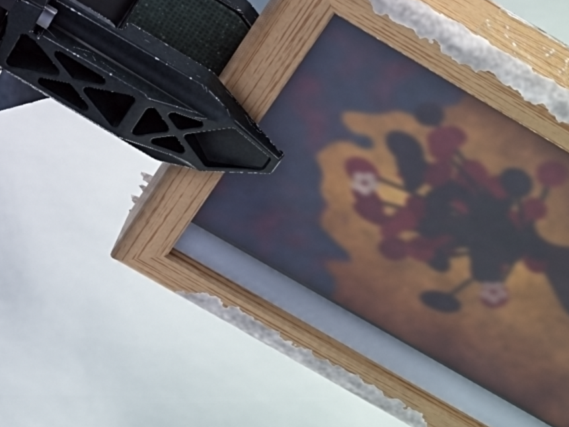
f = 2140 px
Is the point at (x=147, y=398) less than 170 cm away from where the picture was taken?
=> yes
What's the depth to the point at (x=197, y=273)?
=> Close to 59.2 cm.
The point at (x=17, y=96) and the point at (x=562, y=92): which of them is farther from the lens?
=> The point at (x=17, y=96) is more distant.
Depth estimate for the point at (x=103, y=290), please.
=> About 79.5 cm from the camera.
how far is it the point at (x=17, y=96) to the point at (x=197, y=273)
=> Estimated: 43.4 cm.
